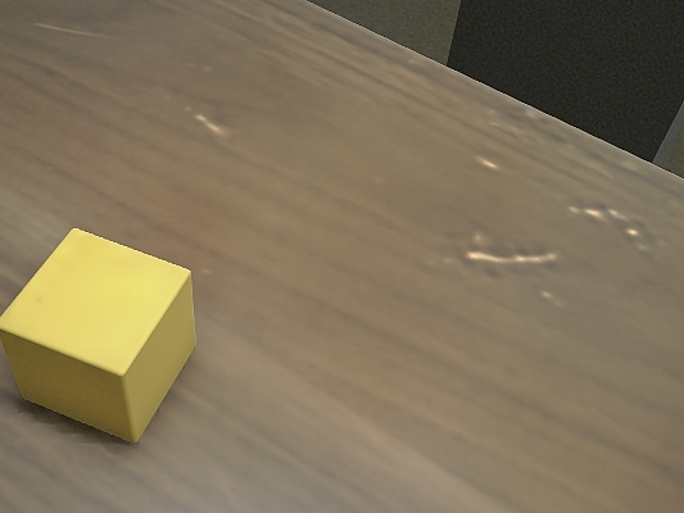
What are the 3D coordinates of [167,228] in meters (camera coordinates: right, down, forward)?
(-0.040, -0.006, 0.194)

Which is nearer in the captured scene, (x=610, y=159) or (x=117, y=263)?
(x=117, y=263)

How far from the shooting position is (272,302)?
18.4 cm

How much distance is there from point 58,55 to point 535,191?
0.429 ft

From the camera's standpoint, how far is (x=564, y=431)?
17.0 centimetres

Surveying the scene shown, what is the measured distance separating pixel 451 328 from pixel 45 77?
0.409 ft

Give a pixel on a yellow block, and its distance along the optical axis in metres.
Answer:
[89, 335], 0.145 metres

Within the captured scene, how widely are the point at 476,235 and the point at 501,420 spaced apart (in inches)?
1.92

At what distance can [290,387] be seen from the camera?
171mm

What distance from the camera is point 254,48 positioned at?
23.9cm

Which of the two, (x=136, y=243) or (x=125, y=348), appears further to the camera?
(x=136, y=243)

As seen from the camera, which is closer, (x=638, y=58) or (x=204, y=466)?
(x=204, y=466)

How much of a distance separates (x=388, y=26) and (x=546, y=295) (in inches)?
63.28

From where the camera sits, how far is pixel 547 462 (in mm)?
165

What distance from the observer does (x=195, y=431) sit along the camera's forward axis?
0.163 meters

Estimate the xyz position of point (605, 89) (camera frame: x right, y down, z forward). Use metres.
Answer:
(0.151, -0.096, 0.493)

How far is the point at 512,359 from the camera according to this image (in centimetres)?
18.0

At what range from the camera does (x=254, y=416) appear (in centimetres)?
16.6
